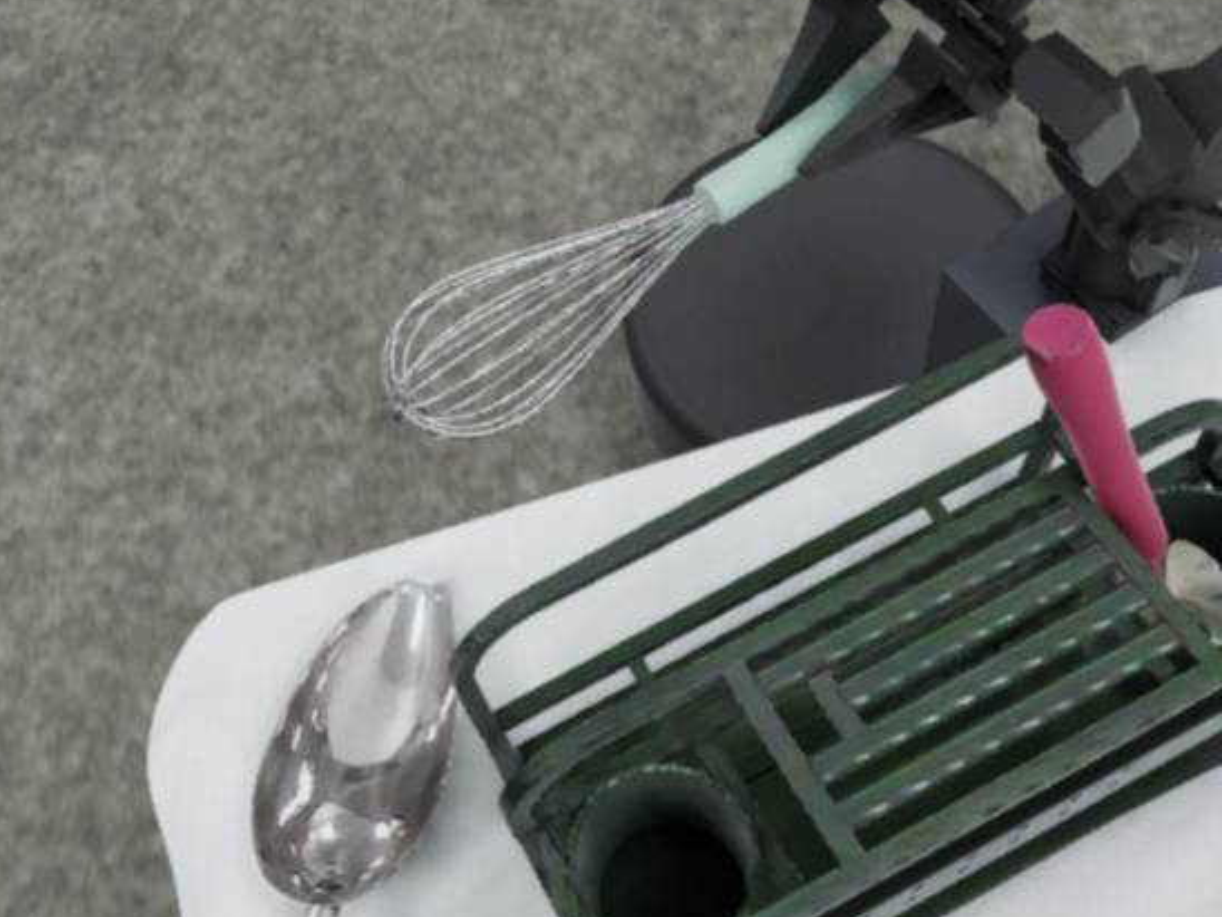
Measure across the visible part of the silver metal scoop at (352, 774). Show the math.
True span: about 19.8 cm
Endpoints: (301, 903), (433, 573)
Apparent span = sqrt((433 - 301)^2 + (903 - 573)^2) = 355 px
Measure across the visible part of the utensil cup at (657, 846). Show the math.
True span: about 7.3 cm
Endpoints: (570, 846), (757, 846)
Apparent span = 757 - 570 = 187 px
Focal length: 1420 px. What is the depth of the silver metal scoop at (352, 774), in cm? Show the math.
Depth = focal length * true span / apparent span = 1420 * 19.8 / 355 = 79.2 cm
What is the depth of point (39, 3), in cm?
218.7
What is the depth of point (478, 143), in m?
1.917
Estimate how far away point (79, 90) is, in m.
2.083
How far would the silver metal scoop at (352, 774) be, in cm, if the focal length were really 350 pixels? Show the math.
Depth = focal length * true span / apparent span = 350 * 19.8 / 355 = 19.5 cm
